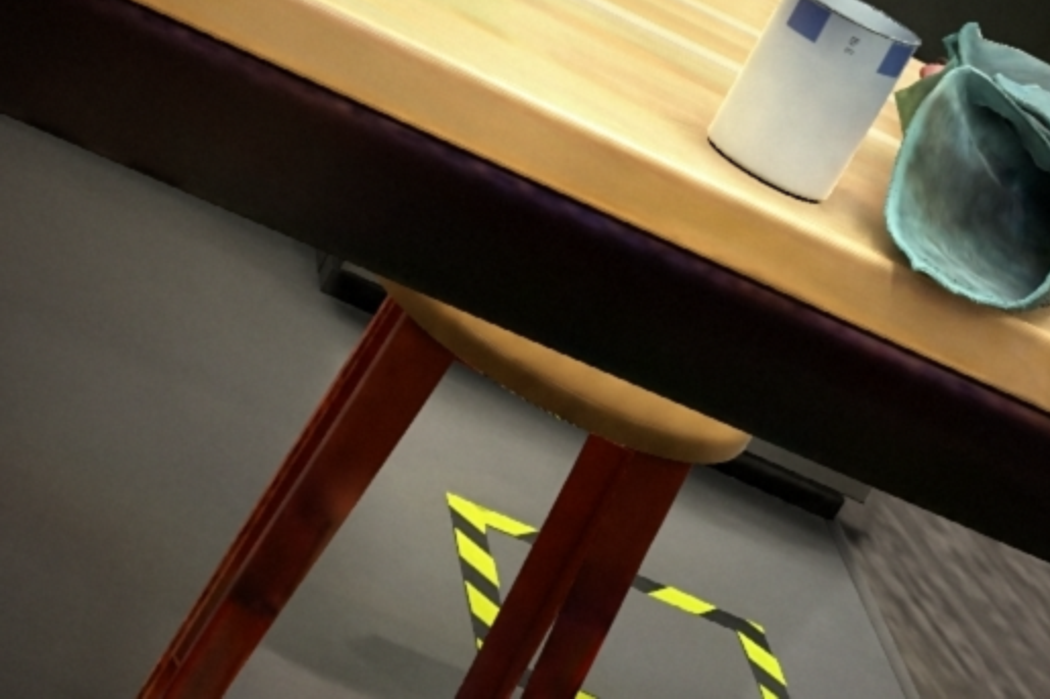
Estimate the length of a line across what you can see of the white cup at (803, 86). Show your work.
Real size: about 7.0 cm
Edges: (748, 56), (872, 124)
Apparent size = sqrt((872 - 748)^2 + (124 - 56)^2) = 141 px
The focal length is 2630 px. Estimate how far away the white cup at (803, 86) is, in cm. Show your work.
Distance = focal length * real size / apparent size = 2630 * 7.0 / 141 = 130.6 cm
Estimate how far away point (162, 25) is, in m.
1.203
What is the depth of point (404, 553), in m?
3.186
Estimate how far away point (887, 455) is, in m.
1.352
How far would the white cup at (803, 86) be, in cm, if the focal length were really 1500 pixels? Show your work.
Distance = focal length * real size / apparent size = 1500 * 7.0 / 141 = 74.5 cm
